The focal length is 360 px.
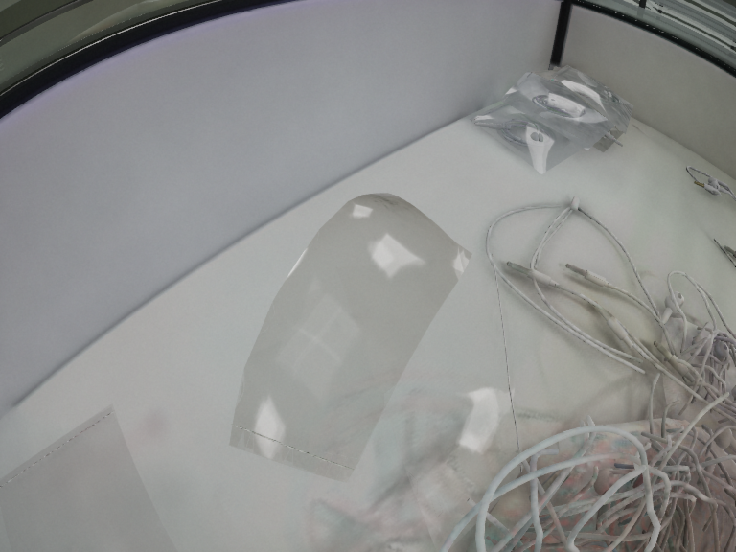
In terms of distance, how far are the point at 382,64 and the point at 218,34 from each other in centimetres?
12.1

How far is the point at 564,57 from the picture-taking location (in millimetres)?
407

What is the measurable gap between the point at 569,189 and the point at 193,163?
26.5cm

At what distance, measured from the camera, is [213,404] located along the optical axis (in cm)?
14.6

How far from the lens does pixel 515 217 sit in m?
0.23

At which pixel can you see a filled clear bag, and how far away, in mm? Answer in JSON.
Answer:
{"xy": [617, 107], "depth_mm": 257}

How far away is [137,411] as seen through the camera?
0.463 ft

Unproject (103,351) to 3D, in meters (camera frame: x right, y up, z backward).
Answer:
(-0.147, -0.042, -0.162)

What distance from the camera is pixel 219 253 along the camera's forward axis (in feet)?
0.69

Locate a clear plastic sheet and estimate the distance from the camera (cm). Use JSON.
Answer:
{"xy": [379, 269], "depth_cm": 16.4}

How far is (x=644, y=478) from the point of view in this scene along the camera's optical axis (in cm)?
7.1

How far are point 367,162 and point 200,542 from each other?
0.26 metres

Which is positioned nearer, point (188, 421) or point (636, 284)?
point (188, 421)

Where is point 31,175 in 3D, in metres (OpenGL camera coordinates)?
(-0.141, 0.042, -0.101)

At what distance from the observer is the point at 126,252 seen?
6.29 inches

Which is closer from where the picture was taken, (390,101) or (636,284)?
(636,284)

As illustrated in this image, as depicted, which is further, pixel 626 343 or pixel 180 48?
pixel 626 343

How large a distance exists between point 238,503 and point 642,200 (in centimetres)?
35.5

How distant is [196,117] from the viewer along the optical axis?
151 mm
